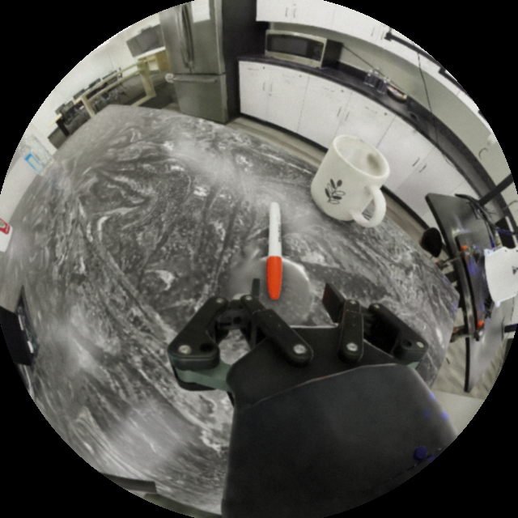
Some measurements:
offset from gripper axis to the white mug located at column 339, row 171 = right: 0.068 m; up: 0.124 m
the white mug located at column 339, row 171 approach depth from the jaw tips = 0.067 m
fingertip plane to the spot at column 378, row 167 = 0.089 m
fingertip centering move for the spot at column 119, row 307 = left: 0.245 m; down: 0.059 m
the spot at column 357, row 240 distance from fingertips = 0.168 m
vertical error from the tool axis to the spot at column 378, row 167, wrist view = up: 0.146 m
approach-axis distance from the gripper tips to the spot at column 119, row 307 = 0.025 m
